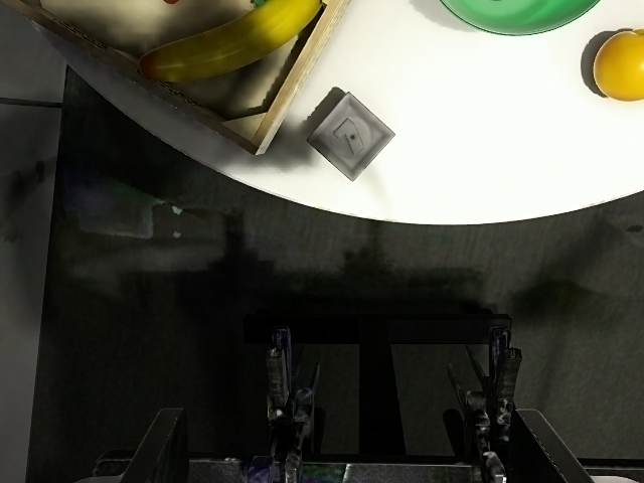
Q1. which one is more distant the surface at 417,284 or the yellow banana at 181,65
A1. surface at 417,284

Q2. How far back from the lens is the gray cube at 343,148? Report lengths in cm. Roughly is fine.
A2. 48

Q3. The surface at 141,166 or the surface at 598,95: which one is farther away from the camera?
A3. surface at 141,166

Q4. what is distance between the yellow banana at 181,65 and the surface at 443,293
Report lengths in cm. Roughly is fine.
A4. 97

